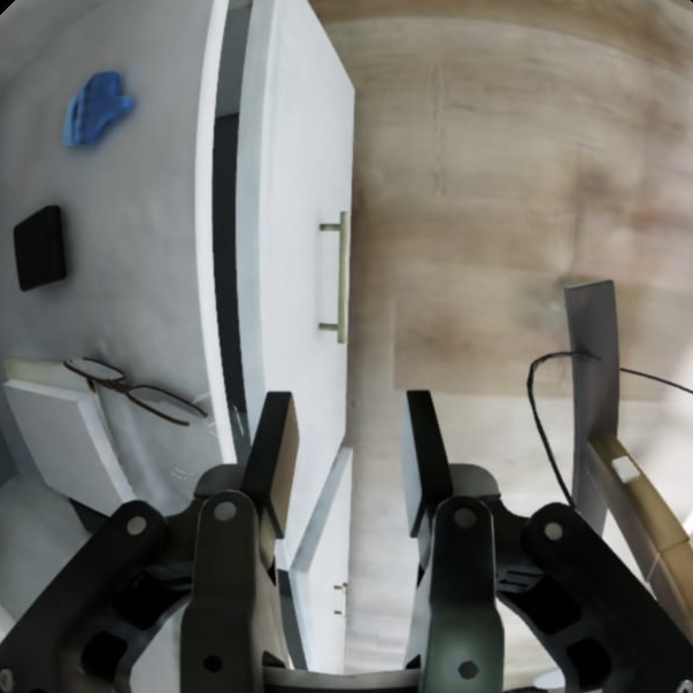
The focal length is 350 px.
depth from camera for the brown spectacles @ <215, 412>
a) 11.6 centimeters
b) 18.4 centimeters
b
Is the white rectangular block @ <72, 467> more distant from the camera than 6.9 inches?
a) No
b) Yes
b
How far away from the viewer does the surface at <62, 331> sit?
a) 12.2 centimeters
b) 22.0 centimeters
b
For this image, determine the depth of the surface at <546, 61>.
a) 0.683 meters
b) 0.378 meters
b
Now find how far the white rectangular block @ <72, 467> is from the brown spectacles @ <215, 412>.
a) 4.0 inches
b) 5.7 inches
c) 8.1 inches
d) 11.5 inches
c
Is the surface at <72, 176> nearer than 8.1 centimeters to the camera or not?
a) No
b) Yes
a
